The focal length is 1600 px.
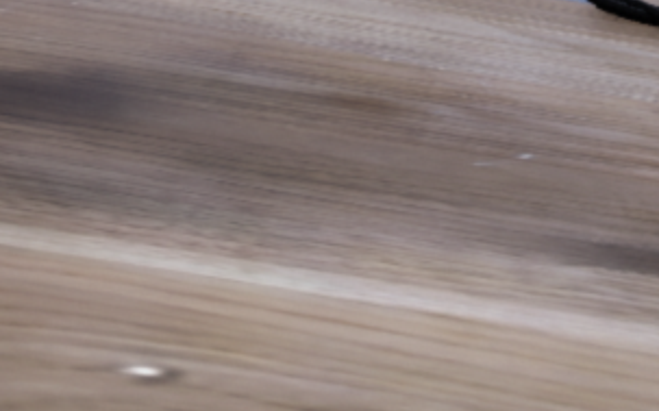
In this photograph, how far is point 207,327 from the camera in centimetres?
27.2

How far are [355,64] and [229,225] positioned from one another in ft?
0.52

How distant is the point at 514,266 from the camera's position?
32.6 cm

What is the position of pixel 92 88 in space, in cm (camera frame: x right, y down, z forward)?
(-5.8, -2.9, 39.9)

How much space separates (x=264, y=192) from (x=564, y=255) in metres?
0.07

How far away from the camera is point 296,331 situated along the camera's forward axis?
0.28 metres

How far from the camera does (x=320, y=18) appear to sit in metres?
0.52

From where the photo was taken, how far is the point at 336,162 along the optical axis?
374mm

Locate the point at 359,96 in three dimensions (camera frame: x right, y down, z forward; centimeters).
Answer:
(0.8, -2.9, 43.5)

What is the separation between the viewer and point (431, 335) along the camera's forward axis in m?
0.28

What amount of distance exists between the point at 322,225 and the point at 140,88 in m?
0.10

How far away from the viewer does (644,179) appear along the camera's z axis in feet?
1.33

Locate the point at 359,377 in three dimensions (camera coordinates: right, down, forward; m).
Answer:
(0.005, 0.028, 0.262)

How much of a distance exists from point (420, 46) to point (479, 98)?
5.7 cm

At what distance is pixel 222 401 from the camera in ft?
0.81

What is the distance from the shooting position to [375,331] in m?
0.28

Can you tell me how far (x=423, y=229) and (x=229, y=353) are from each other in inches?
3.39
